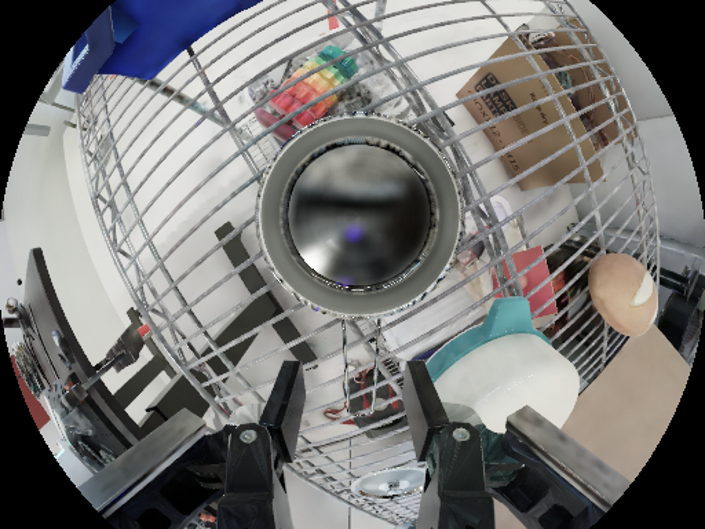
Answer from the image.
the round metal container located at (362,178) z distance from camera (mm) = 127
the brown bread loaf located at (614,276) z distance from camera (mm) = 106
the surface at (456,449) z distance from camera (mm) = 46
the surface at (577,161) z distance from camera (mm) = 450
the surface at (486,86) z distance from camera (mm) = 558
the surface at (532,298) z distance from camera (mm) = 318
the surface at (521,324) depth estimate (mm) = 129
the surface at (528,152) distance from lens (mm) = 625
